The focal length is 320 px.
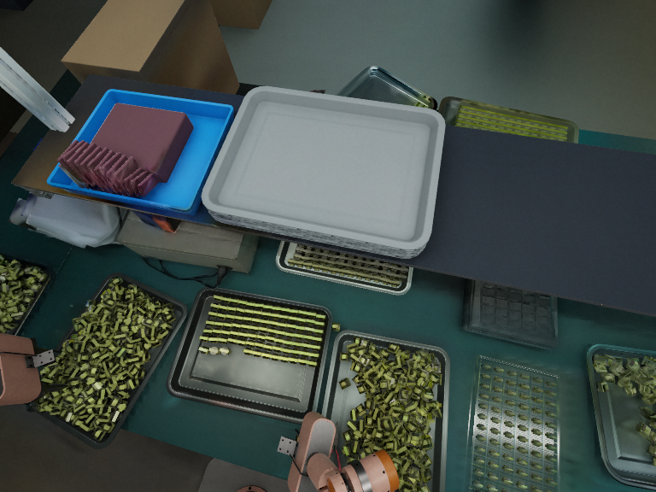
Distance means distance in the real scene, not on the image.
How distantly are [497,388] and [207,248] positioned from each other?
0.805 m

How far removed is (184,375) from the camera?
845 mm

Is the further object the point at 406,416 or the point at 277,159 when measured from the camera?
the point at 406,416

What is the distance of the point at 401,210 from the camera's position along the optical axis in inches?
21.03

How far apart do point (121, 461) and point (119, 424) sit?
2.926 ft

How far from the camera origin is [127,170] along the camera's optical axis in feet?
1.854

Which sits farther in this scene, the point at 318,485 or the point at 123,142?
the point at 123,142

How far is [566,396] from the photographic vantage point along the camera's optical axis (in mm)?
782

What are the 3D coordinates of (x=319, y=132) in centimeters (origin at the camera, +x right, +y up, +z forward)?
(-1.5, 21.5, 60.6)

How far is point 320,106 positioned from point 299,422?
716 millimetres

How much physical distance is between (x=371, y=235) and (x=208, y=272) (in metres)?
0.630

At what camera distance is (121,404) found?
0.798 metres

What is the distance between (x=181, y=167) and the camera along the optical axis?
63.3 centimetres

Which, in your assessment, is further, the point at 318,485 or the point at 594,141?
the point at 594,141

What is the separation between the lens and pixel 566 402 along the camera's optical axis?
0.777 meters

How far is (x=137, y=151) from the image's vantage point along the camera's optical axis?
599mm

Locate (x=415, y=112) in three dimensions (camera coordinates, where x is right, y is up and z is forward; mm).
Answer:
(162, 248, 593)

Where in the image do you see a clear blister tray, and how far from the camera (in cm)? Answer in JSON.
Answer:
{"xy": [472, 443], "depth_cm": 73.9}
